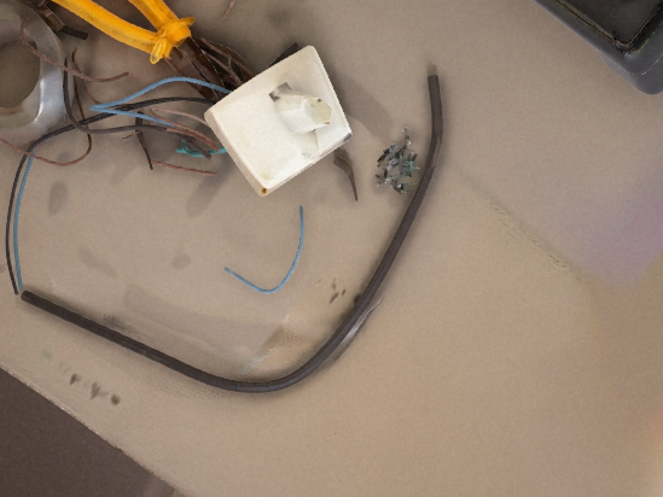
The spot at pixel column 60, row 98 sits 6.2 ft from the camera.
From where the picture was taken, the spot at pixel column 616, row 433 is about 5.6 ft away.
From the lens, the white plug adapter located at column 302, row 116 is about 5.8 ft away.
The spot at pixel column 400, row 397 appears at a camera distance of 5.8 ft.
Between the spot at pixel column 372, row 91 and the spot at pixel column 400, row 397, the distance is 0.8 ft.
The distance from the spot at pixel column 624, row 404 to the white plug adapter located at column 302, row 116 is 1.1 ft.
